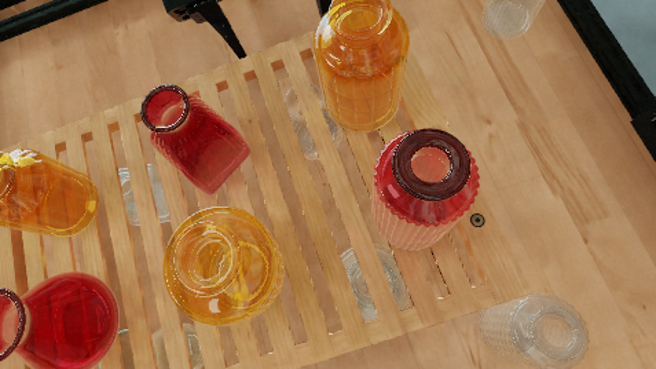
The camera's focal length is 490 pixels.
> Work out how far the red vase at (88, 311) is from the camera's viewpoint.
33.8 centimetres.
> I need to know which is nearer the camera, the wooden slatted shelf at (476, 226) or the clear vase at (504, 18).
The wooden slatted shelf.
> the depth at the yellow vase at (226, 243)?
27.9 centimetres.
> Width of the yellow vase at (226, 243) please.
7.3 centimetres.
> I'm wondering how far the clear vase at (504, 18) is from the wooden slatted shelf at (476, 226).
28.4 centimetres.
